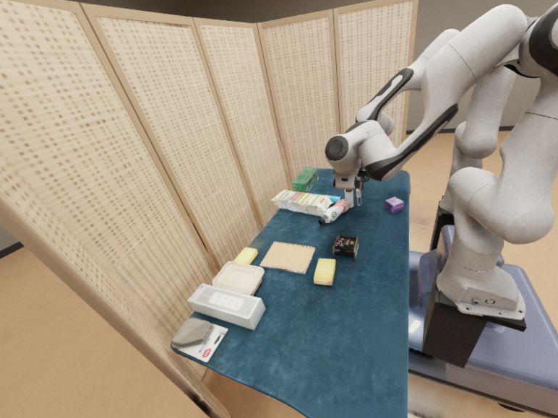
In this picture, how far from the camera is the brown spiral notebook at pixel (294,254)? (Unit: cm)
Approx. 96.7cm.
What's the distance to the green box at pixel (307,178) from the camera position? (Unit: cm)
Approx. 138.5cm.
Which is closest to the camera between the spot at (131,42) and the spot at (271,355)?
The spot at (271,355).
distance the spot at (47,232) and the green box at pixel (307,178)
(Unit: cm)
Approx. 111.7cm.
